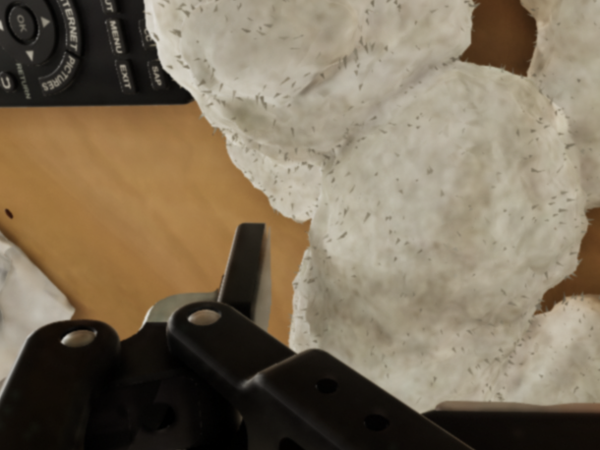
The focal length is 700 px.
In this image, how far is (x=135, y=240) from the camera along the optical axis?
25.5 cm

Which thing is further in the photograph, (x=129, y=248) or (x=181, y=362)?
(x=129, y=248)

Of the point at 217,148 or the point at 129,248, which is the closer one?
the point at 217,148

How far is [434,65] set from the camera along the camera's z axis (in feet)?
0.417

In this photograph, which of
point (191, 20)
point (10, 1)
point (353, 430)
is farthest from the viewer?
point (10, 1)

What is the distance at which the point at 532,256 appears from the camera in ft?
0.413

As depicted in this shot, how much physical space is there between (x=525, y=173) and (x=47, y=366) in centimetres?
8.2

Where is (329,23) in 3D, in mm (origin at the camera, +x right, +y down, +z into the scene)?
(4, -31, 108)

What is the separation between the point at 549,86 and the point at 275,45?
63 mm

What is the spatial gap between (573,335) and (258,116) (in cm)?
8.4

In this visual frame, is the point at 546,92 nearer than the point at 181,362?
No

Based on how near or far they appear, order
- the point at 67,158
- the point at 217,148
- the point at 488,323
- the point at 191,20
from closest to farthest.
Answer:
the point at 191,20 < the point at 488,323 < the point at 217,148 < the point at 67,158

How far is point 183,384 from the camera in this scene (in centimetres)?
11.1

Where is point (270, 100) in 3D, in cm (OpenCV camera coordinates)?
(-0.5, -2.1, 11.7)

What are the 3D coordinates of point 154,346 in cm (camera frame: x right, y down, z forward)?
(-2.4, 2.0, 11.6)

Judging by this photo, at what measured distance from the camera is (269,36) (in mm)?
106

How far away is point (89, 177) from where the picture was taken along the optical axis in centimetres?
25.3

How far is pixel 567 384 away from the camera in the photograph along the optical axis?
149 mm

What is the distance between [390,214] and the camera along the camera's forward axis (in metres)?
0.124

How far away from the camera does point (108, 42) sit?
193mm

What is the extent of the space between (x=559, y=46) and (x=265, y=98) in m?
0.062

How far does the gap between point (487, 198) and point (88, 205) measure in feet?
0.581

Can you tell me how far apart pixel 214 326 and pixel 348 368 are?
26 millimetres
